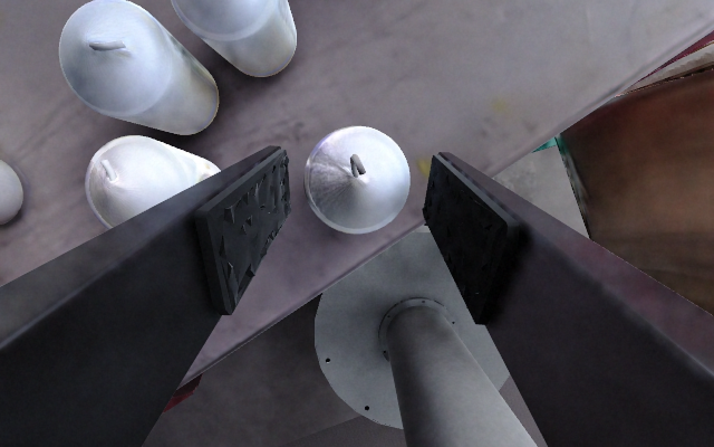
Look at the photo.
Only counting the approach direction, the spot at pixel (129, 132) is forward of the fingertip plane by 5 centimetres.
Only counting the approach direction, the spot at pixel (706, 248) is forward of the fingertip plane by 16 centimetres.
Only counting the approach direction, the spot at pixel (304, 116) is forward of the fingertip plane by 5 centimetres.
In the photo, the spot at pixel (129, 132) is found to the left of the gripper.
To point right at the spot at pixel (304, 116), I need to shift 3 centimetres left and 2 centimetres up.
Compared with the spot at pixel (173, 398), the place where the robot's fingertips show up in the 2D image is higher.
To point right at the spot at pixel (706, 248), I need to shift 37 centimetres right and 12 centimetres down.
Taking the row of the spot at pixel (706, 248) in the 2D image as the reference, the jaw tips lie above it.
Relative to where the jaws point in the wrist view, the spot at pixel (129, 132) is 1 centimetre up.
